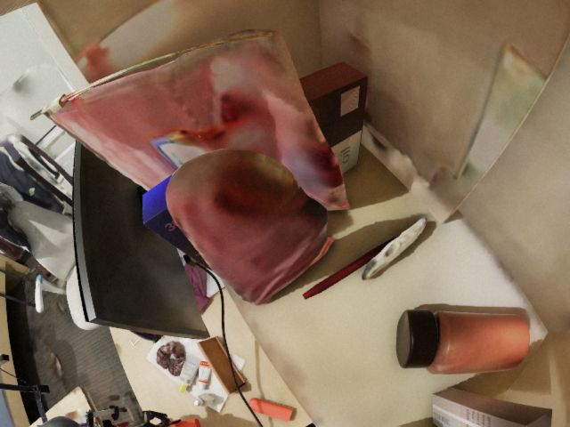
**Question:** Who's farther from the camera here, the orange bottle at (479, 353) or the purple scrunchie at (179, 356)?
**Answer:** the purple scrunchie

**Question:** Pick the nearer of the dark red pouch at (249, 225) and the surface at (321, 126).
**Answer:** the dark red pouch at (249, 225)

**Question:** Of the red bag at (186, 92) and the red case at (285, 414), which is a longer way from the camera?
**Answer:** the red case

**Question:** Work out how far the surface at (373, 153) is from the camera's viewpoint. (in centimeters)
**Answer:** 27 cm

